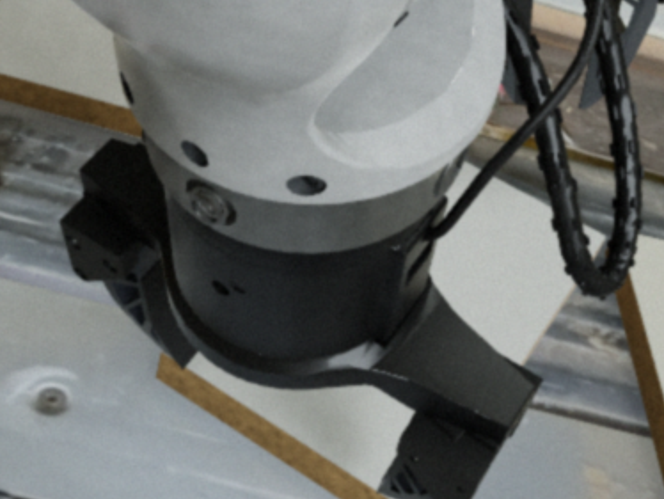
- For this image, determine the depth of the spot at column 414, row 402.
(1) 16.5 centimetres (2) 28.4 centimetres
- (2) 28.4 centimetres
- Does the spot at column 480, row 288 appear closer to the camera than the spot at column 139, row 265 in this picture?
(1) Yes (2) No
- (2) No
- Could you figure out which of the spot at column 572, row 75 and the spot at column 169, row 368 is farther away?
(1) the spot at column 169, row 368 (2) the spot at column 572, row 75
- (1) the spot at column 169, row 368
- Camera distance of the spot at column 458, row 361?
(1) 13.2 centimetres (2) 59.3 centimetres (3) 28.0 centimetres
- (3) 28.0 centimetres
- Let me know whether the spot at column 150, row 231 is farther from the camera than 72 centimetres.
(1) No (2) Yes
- (1) No
